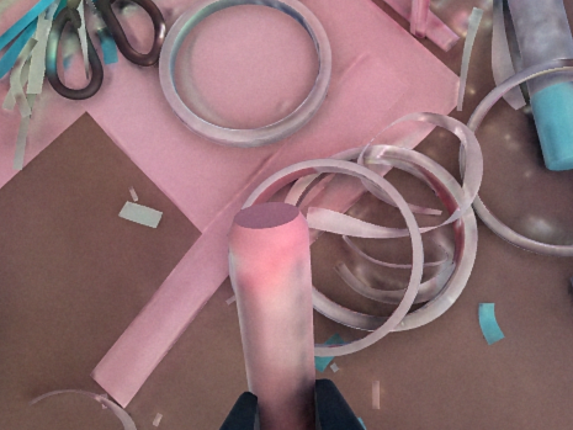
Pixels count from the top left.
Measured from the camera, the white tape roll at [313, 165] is 26.1 cm away.
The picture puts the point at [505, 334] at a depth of 26.8 cm.
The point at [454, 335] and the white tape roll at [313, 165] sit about 10.3 cm from each other.
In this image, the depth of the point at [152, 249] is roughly 28.5 cm.
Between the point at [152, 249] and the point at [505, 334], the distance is 17.3 cm.
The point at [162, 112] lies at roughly 30.0 cm from the camera.
